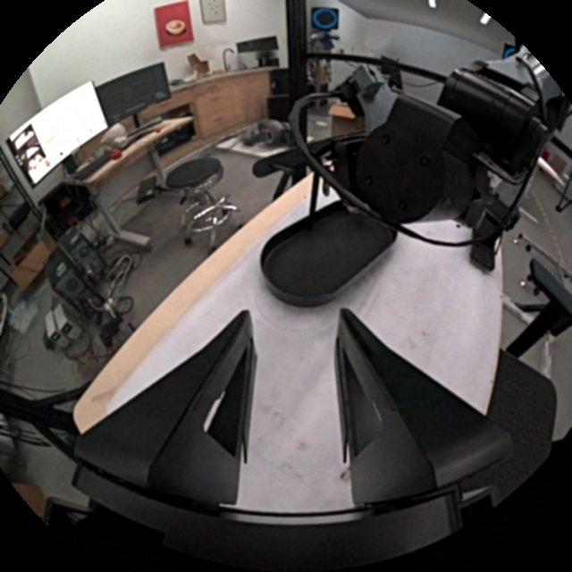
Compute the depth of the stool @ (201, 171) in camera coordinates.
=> 100.6cm
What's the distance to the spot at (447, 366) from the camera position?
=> 28.5cm
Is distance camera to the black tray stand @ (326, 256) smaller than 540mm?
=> Yep
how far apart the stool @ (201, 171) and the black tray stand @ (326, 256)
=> 92.7cm
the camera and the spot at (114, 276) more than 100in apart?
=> Nope
